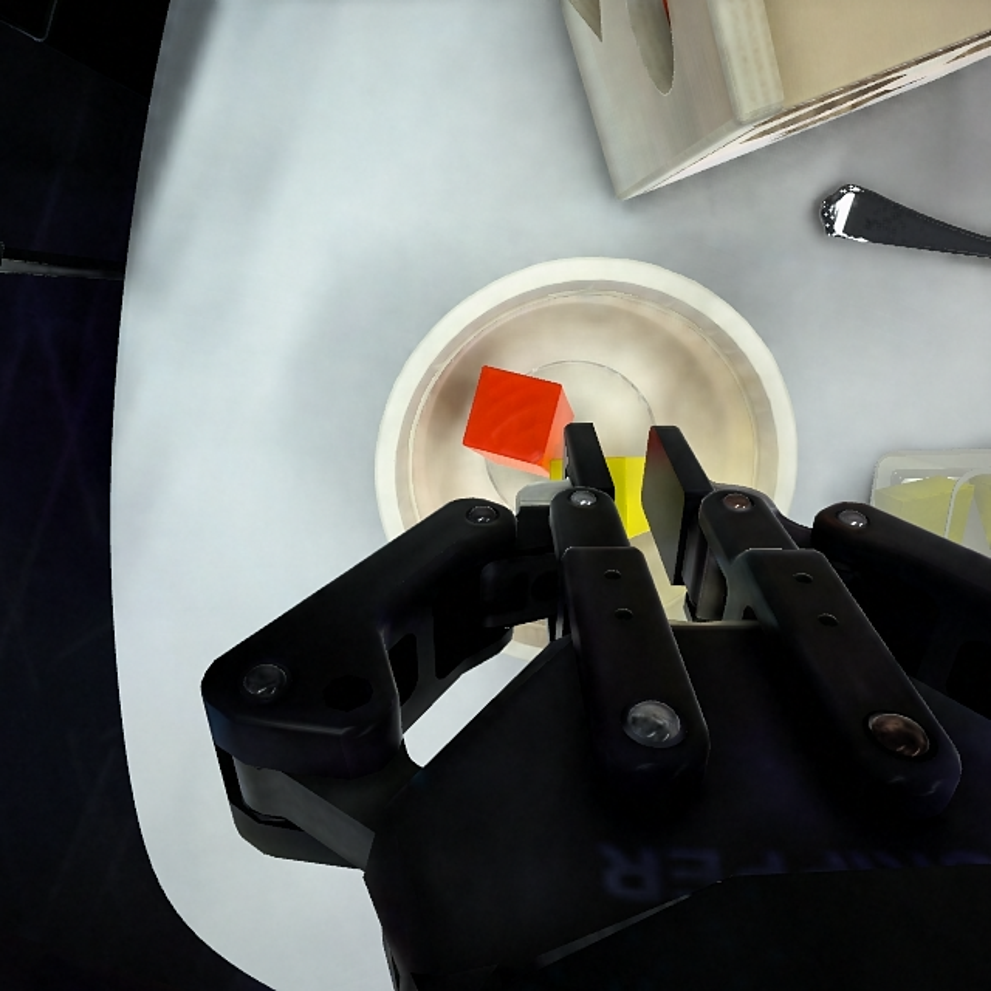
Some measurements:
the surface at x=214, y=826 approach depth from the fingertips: 3.4 in.
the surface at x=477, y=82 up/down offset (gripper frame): Up by 3.4 in.
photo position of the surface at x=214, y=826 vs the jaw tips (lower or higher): Lower.
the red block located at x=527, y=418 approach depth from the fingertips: 2.6 in.
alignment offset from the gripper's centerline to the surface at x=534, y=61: Left by 0.6 in, up by 3.6 in.
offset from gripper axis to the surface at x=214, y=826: Left by 7.0 in, down by 10.1 in.
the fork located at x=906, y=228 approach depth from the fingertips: 5.9 in.
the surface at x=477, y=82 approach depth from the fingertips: 6.3 in.
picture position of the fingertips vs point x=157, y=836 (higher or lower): Higher.
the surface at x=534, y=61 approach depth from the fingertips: 6.4 in.
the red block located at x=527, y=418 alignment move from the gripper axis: Left by 0.7 in, down by 0.7 in.
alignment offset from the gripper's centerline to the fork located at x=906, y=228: Right by 5.5 in, up by 1.3 in.
